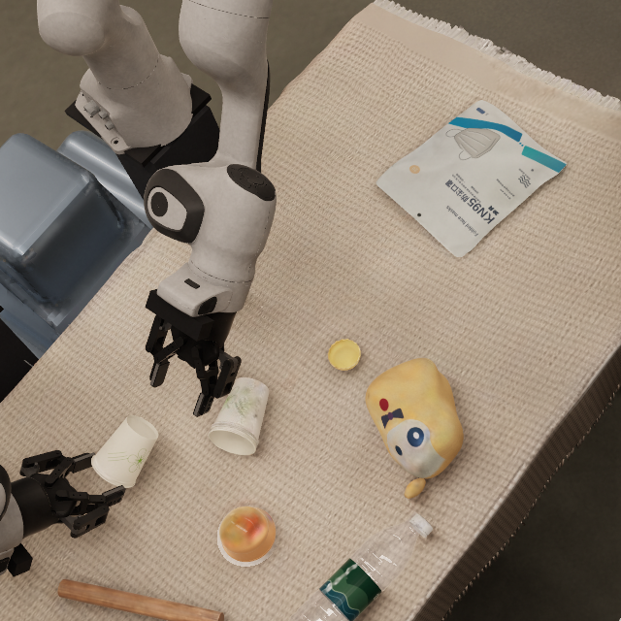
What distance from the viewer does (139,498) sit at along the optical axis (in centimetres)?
168.2

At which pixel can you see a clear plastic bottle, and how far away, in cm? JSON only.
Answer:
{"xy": [394, 552], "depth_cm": 150.7}

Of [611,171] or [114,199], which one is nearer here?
[611,171]

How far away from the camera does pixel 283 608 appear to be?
1563mm

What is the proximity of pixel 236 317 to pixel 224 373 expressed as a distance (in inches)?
9.64

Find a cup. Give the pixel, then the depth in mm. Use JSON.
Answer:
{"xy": [236, 437], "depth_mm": 1689}

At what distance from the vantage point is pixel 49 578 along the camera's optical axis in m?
1.653

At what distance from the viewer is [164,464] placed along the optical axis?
1699 millimetres

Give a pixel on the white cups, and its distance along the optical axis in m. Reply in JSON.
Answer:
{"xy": [244, 395], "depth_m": 1.657}

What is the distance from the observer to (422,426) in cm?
154.2

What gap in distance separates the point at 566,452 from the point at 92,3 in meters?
0.930

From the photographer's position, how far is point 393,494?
1.605m

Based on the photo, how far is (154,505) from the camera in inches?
65.81

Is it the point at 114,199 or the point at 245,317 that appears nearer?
the point at 245,317

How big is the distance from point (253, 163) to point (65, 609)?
671 mm

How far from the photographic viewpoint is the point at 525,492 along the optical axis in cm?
162.6

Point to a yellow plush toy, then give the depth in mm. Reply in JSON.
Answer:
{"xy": [424, 438], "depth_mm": 1537}

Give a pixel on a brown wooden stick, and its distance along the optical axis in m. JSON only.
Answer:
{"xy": [97, 597], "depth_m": 1.595}

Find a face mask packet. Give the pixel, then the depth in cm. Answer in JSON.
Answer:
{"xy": [482, 148], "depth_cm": 181.0}

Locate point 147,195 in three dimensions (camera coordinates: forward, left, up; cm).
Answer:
(152.5, 21.2, 15.0)

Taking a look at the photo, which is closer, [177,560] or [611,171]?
[177,560]

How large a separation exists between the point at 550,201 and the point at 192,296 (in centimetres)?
61.0

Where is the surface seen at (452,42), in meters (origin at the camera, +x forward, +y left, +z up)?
(1.956, -0.237, 0.448)
